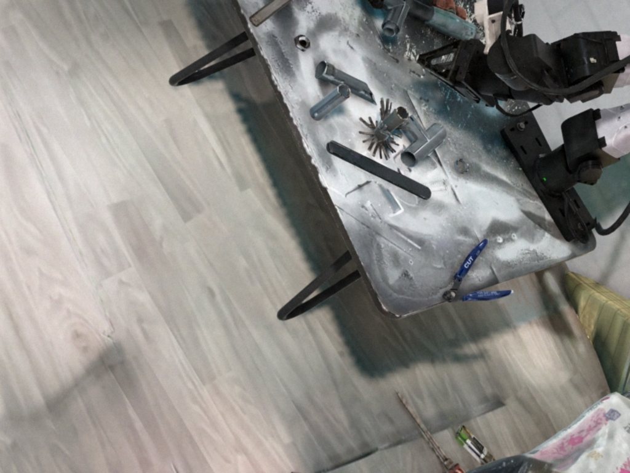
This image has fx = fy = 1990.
How far is the long flat black bar at (342, 152) from me, looking through this camera? (Unit: m) Use a full sentence. In this image, the depth of the long flat black bar at (342, 152) is roughly 2.77 metres.
Is the separation between the red screwdriver at (451, 465) and the camera under 2.4 metres? No
If I'm looking through this camera, how far away is the spot at pixel (429, 295)? (Unit: m) Use a full sentence. The spot at pixel (429, 295) lies at roughly 2.76 metres from the camera.
From this vantage point, how far off is the grey tee fitting at (421, 137)? (Unit: m) Use a full sentence. The distance between the lens and the grey tee fitting at (421, 137) is 2.84 metres.
Let me know the depth of the blue handled cutting pliers at (454, 297). (Unit: m) Use a full sentence. Looking through the camera, the blue handled cutting pliers at (454, 297) is about 2.78 metres away.
Does the spot at pixel (306, 132) fall at a range of less than 6 metres from the camera? Yes
Give an estimate of the distance between the red screwdriver at (451, 465) and the spot at pixel (571, 172). (Unit: m) Use a full sentence. The distance from the red screwdriver at (451, 465) to the spot at pixel (571, 172) is 0.48 metres.
If you measured straight from the spot at pixel (593, 33) to the blue handled cutting pliers at (454, 297) with a ruler, what would you get? (Unit: m) Use a full sentence. The distance separating the spot at pixel (593, 33) and the blue handled cutting pliers at (454, 297) is roughly 0.41 metres.
